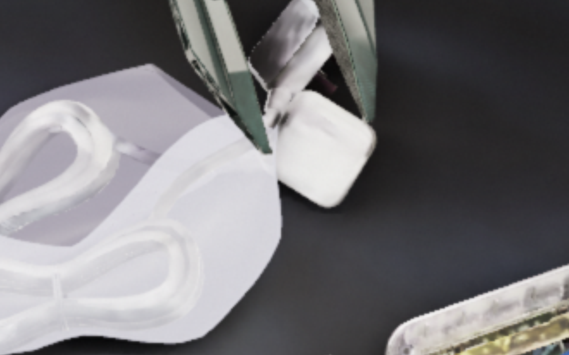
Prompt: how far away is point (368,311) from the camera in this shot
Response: The camera is 1181 mm from point (368,311).

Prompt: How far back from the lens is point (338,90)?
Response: I'd say 1215 mm.

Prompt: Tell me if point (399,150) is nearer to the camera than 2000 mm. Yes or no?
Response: Yes.

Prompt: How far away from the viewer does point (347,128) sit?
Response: Roughly 1173 mm.

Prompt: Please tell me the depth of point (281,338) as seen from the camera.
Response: Maybe 1177 mm.

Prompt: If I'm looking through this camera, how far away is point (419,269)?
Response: The depth is 1187 mm.

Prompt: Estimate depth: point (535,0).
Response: About 1228 mm from the camera.

